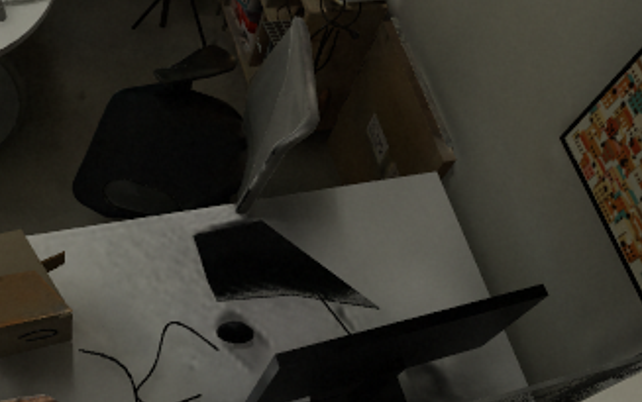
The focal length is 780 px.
Question: i need the depth for the office chair @ x=158, y=171
Report lengths in feet. Use a full sentence.
Answer: The z-distance from the camera to the office chair @ x=158, y=171 is 8.2 ft.

Question: What depth does the camera see point x=238, y=351 at? Report lengths in feet. Use a full sentence.
Answer: Point x=238, y=351 has a depth from the camera of 6.6 ft.

Question: Depth estimate for point x=89, y=263, please. Report lengths in feet. Use a full sentence.
Answer: Point x=89, y=263 sits 6.7 ft from the camera.

Question: Would you say point x=521, y=79 lies more than 4 ft from where the camera is?
Answer: yes

Question: What's the camera depth reading for point x=110, y=253? Report lengths in feet. Use a full sentence.
Answer: In this image, the depth of point x=110, y=253 is roughly 6.8 ft.

Question: I want the one farther from the camera, point x=30, y=124 or point x=197, y=214. Use a full sentence.
Answer: Comparing point x=197, y=214 and point x=30, y=124, the more distant object is point x=30, y=124.

Question: Less than 20 ft between the lens and point x=67, y=181?
Answer: yes

